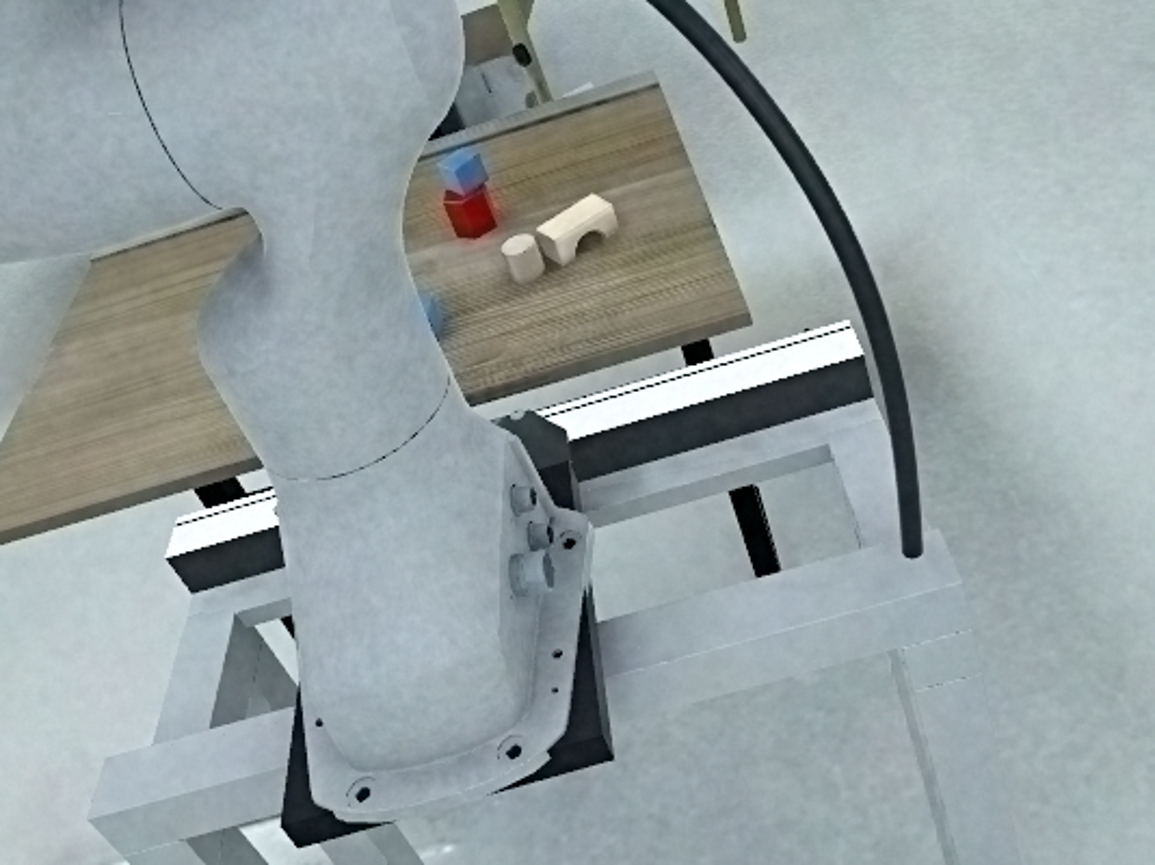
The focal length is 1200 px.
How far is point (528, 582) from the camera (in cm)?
62.6
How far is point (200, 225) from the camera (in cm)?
124.9
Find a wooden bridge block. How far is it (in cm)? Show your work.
Position in the image: (587, 219)
Edges: (544, 250), (611, 208)
Size in the image = √((611 - 544)² + (250 - 208)²) = 79 px
Physical size ≈ 6.7 cm
Depth = focal length × physical size / size in the image = 1200 × 6.7 / 79 = 101.8 cm
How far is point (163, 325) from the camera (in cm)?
110.6
